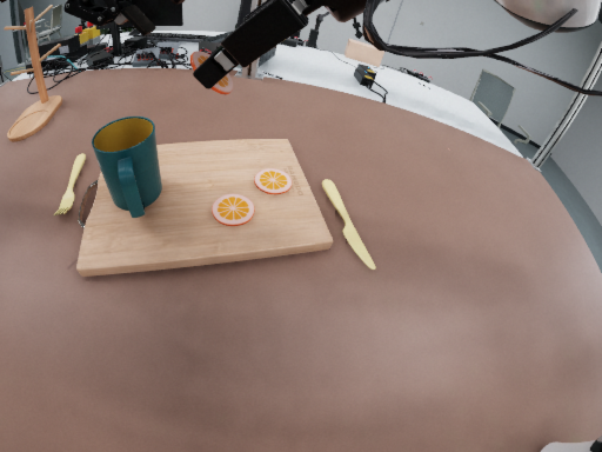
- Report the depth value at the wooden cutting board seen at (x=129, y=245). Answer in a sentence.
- It's about 28.4cm away.
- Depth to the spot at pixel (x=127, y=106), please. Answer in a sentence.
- It's about 51.4cm away.
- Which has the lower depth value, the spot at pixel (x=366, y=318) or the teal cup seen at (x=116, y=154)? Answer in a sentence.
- The teal cup seen at (x=116, y=154) is closer.
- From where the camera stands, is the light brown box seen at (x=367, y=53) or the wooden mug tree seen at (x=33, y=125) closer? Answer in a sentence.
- The wooden mug tree sits closer.
